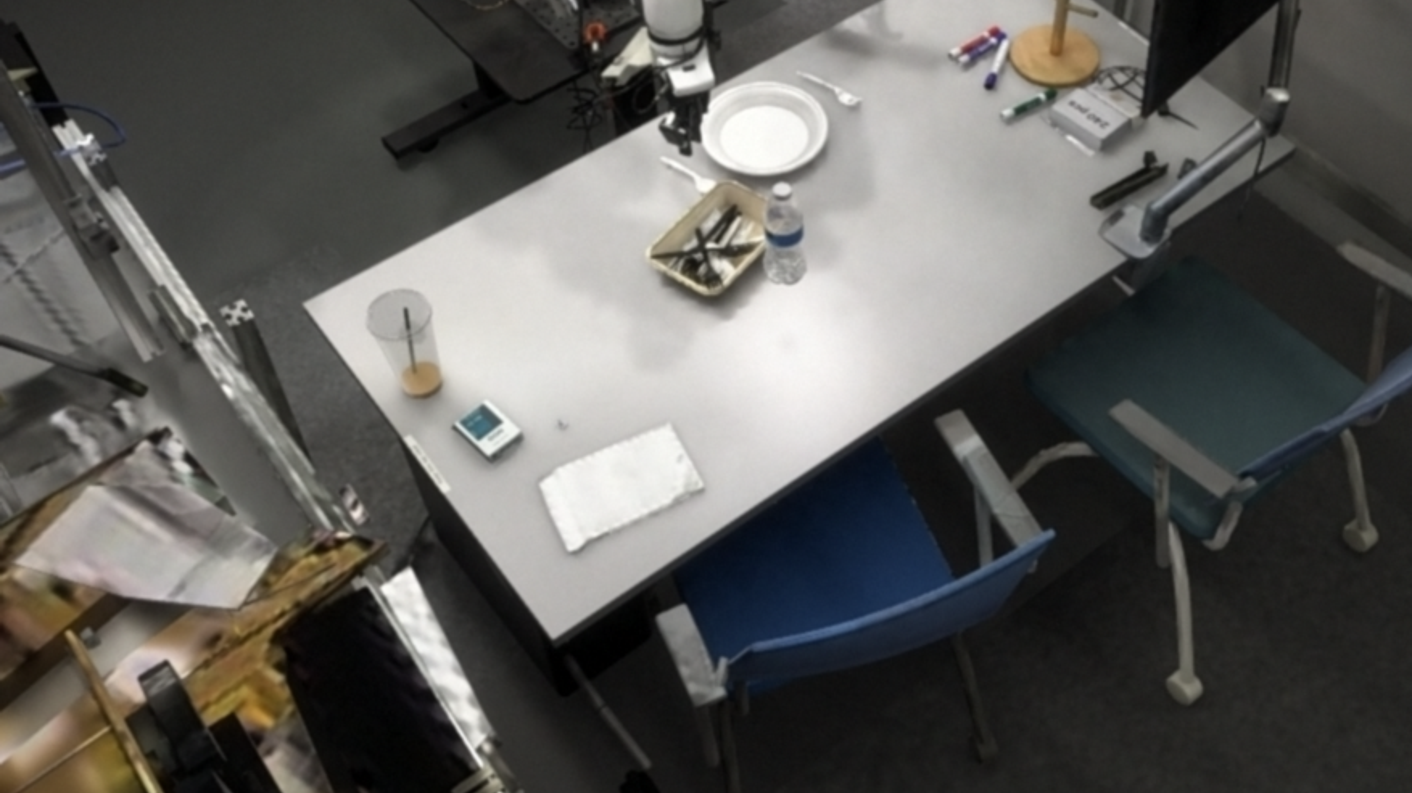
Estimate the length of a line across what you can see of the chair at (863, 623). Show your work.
Physical span ≈ 51.3 cm
Edge pixels: (685, 688), (1036, 561)
Apparent span = √((1036 − 685)² + (688 − 561)²) = 373 px
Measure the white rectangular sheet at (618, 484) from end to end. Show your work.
Physical span ≈ 21.8 cm
Edge pixels: (552, 518), (685, 452)
Apparent span = √((685 − 552)² + (518 − 452)²) = 148 px
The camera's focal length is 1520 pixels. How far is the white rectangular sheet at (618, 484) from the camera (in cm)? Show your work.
Distance from the camera = focal length × physical span / apparent span = 1520 × 21.8 / 148 = 223.9 cm
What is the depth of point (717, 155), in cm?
261.2
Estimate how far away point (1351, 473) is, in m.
2.855
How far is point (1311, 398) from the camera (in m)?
2.667
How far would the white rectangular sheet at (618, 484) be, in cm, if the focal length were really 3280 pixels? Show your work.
Distance from the camera = focal length × physical span / apparent span = 3280 × 21.8 / 148 = 483.1 cm
